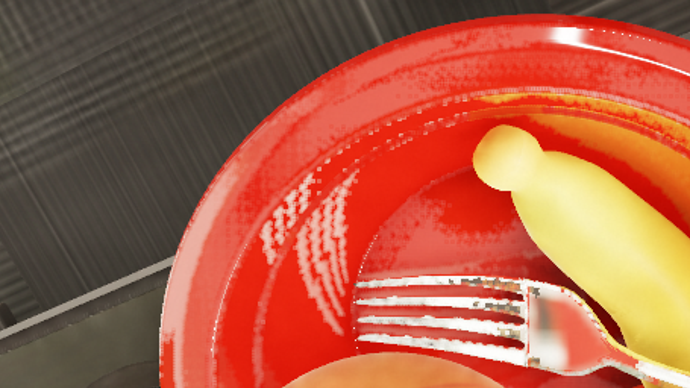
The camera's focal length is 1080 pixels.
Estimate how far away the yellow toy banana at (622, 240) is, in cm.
25.8
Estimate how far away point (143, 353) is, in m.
0.319
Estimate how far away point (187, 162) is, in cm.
107.6
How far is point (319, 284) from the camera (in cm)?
28.4
